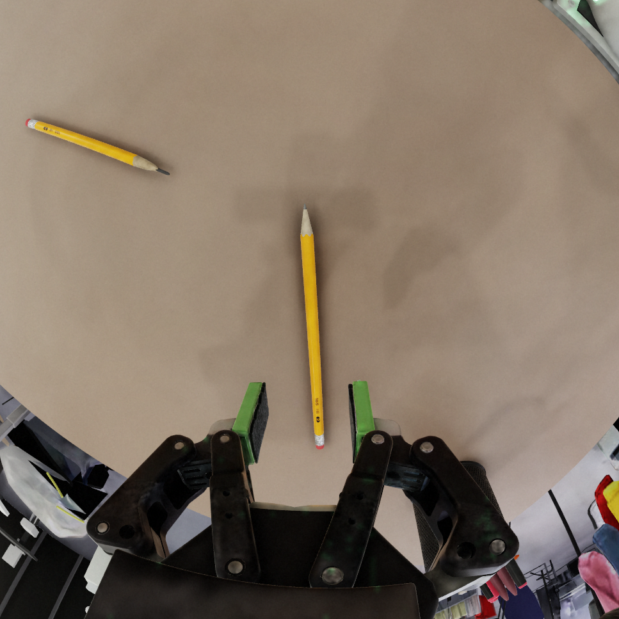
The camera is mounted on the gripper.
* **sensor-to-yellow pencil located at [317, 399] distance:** 21 centimeters
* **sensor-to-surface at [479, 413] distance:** 22 centimeters
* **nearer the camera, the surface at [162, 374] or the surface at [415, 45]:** the surface at [415, 45]
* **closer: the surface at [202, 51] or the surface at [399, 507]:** the surface at [202, 51]
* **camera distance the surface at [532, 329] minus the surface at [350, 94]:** 5 centimeters
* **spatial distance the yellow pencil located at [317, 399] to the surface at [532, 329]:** 17 centimeters
